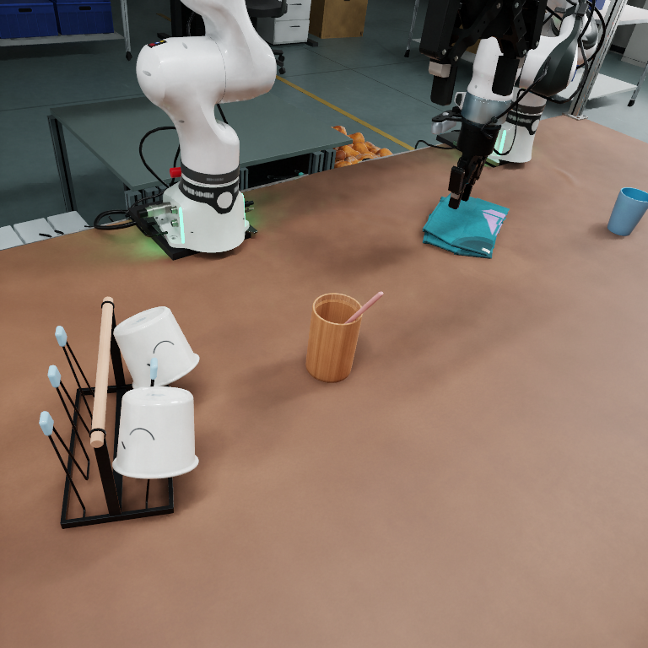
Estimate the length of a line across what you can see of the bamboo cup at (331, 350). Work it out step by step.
True size ≈ 14.8 cm
Edge pixels: (328, 382), (339, 293)
Size in the image = √((339 − 328)² + (382 − 293)²) = 90 px
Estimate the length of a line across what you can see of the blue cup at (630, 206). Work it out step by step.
True size ≈ 12.4 cm
Edge pixels: (620, 235), (637, 189)
Size in the image = √((637 − 620)² + (235 − 189)²) = 49 px
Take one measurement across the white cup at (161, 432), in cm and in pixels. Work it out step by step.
True size ≈ 8.4 cm
Edge pixels: (119, 432), (193, 432)
Size in the image = 193 − 119 = 74 px
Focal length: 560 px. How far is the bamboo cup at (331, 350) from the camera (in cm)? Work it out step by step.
Distance from the camera = focal length × true size / size in the image = 560 × 14.8 / 90 = 92.1 cm
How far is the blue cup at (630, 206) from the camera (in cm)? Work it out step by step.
Distance from the camera = focal length × true size / size in the image = 560 × 12.4 / 49 = 141.7 cm
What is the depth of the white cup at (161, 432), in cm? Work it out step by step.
Distance from the camera = focal length × true size / size in the image = 560 × 8.4 / 74 = 63.6 cm
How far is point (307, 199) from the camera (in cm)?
142.4
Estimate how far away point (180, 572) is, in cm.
66.6
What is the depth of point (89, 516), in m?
0.69
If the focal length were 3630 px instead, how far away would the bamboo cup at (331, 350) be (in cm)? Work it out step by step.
Distance from the camera = focal length × true size / size in the image = 3630 × 14.8 / 90 = 596.9 cm
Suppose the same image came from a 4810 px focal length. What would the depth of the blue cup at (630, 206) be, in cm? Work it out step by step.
Distance from the camera = focal length × true size / size in the image = 4810 × 12.4 / 49 = 1217.2 cm
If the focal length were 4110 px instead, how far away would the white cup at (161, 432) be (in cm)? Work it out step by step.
Distance from the camera = focal length × true size / size in the image = 4110 × 8.4 / 74 = 466.5 cm
